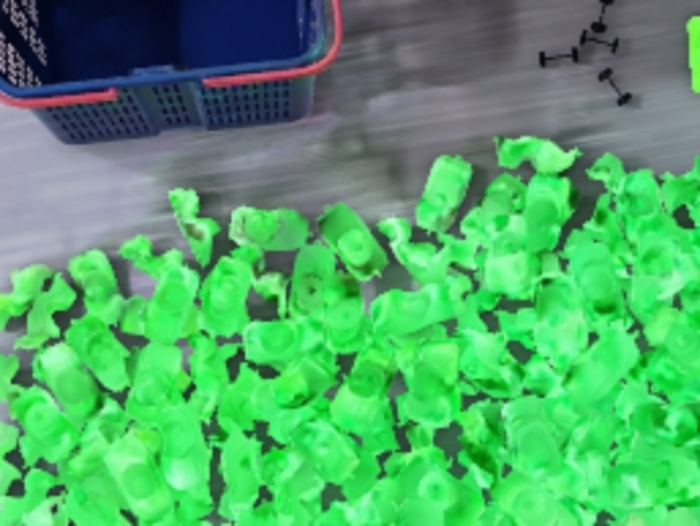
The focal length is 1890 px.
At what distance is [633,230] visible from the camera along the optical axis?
53.02 inches

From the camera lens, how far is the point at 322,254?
4.539 ft

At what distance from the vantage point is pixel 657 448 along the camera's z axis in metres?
1.187

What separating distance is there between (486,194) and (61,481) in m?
0.372

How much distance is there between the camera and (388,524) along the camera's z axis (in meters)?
1.266

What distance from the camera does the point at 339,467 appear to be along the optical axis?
1.245m

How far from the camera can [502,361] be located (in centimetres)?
131.1

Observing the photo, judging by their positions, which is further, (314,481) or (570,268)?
(570,268)

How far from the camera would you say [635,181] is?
4.444ft

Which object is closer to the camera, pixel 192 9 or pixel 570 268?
pixel 570 268

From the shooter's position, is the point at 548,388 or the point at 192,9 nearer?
the point at 548,388

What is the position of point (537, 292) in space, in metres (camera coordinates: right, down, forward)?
(0.127, 0.020, 1.289)

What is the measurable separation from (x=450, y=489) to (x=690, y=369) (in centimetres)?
17.5

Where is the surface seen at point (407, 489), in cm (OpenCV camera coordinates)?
(3.8, 15.0, 125.5)

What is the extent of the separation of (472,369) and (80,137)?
0.345m

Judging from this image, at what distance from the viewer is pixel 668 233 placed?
4.491 ft

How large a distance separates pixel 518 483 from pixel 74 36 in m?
0.510
